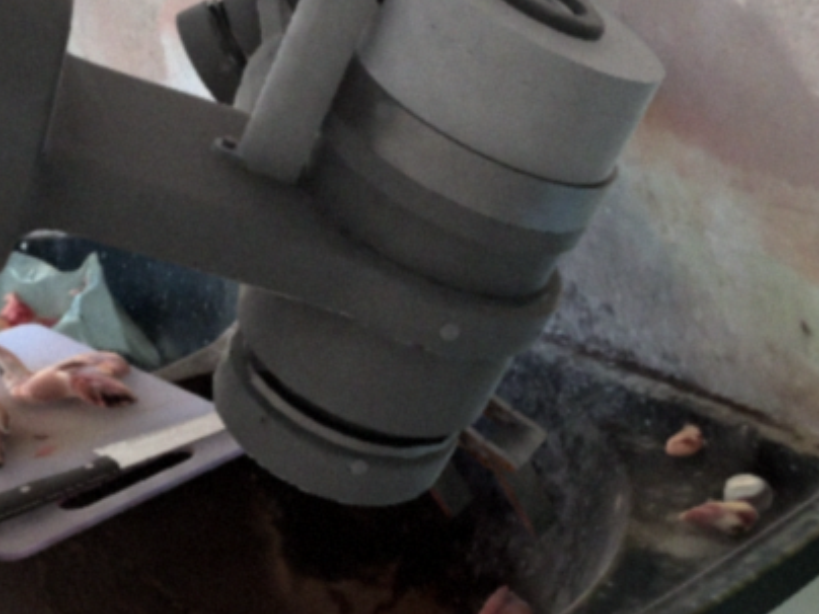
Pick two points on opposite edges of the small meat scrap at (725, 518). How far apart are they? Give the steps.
True size ≈ 4.6 cm
Edge pixels: (679, 518), (757, 518)
Apparent size = 757 - 679 = 78 px
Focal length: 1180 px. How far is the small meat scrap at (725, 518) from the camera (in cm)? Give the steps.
Distance from the camera = focal length × true size / apparent size = 1180 × 4.6 / 78 = 69.6 cm
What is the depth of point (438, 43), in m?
0.270
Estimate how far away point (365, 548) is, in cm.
96.0
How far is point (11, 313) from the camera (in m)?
1.154
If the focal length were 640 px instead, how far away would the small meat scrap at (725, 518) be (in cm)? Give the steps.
Distance from the camera = focal length × true size / apparent size = 640 × 4.6 / 78 = 37.7 cm
